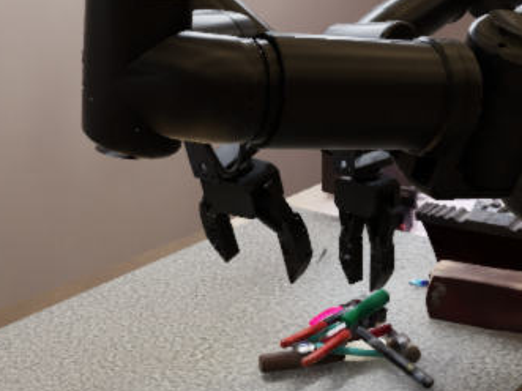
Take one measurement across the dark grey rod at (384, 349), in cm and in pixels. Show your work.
Real size ≈ 14.2 cm
Endpoints: (357, 329), (432, 386)
Apparent size = √((432 - 357)² + (386 - 329)²) = 94 px
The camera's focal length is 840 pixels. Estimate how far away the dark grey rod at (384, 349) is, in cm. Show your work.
Distance from the camera = focal length × real size / apparent size = 840 × 14.2 / 94 = 126.9 cm
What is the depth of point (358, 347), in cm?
123.3
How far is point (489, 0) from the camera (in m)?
1.206
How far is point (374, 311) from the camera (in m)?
1.279
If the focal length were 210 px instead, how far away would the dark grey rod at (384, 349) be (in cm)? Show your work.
Distance from the camera = focal length × real size / apparent size = 210 × 14.2 / 94 = 31.7 cm
